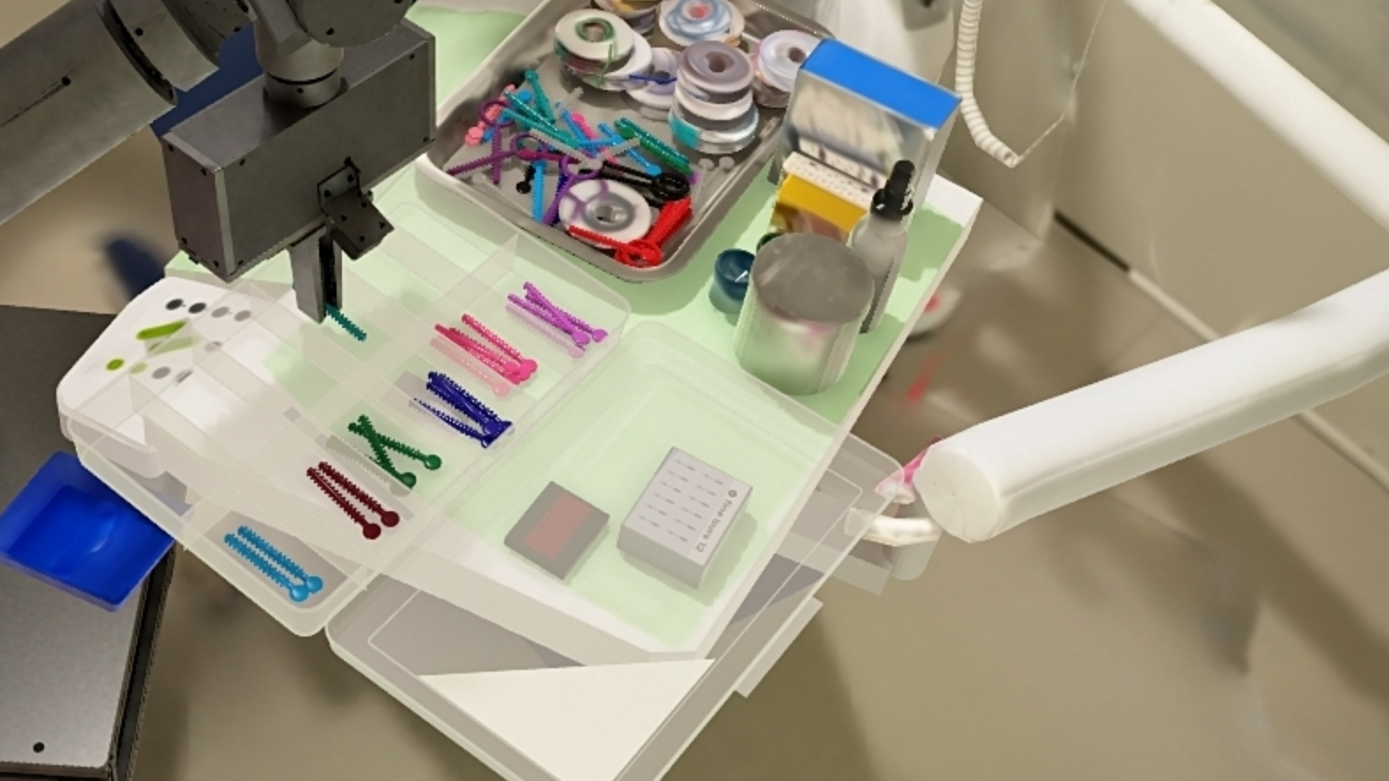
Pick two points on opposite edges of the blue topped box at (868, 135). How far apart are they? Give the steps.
True size ≈ 11.0 cm
Opposite edges: (788, 105), (939, 162)
Size in the image = √((939 − 788)² + (162 − 105)²) = 161 px
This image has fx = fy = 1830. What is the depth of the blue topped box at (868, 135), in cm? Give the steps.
Depth = focal length × true size ÷ size in the image = 1830 × 11.0 ÷ 161 = 125.0 cm
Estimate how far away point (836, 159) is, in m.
1.24
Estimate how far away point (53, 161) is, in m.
0.87
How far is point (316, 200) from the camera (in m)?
1.03
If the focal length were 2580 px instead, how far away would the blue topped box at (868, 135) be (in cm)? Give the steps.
Depth = focal length × true size ÷ size in the image = 2580 × 11.0 ÷ 161 = 176.3 cm
